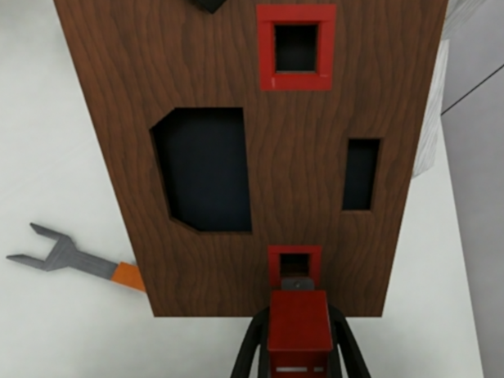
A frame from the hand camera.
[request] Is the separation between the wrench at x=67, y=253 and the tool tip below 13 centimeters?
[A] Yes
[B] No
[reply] B
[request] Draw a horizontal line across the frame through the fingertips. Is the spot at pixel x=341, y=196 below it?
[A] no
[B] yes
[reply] A
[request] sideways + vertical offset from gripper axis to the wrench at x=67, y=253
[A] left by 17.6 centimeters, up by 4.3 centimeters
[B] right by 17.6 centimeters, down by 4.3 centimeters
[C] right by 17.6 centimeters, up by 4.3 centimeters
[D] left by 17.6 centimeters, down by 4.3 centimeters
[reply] D
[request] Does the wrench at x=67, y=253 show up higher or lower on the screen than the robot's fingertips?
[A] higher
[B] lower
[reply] A
